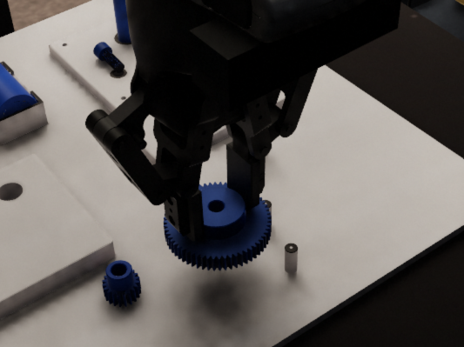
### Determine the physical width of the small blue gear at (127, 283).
The width of the small blue gear at (127, 283) is 2.2 cm.

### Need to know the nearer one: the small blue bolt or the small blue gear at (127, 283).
In this photo, of the small blue bolt and the small blue gear at (127, 283), the one closer to the camera is the small blue gear.

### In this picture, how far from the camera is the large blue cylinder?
The estimated depth of the large blue cylinder from the camera is 63.2 cm.

